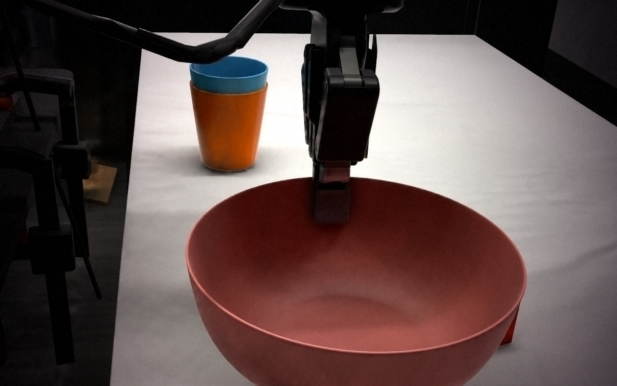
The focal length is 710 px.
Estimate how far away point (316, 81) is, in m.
0.402
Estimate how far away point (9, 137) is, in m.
0.734
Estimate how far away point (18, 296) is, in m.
2.161
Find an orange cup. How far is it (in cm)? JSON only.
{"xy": [228, 128], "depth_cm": 68.4}
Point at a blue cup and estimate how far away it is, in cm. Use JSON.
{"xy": [210, 79], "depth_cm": 66.1}
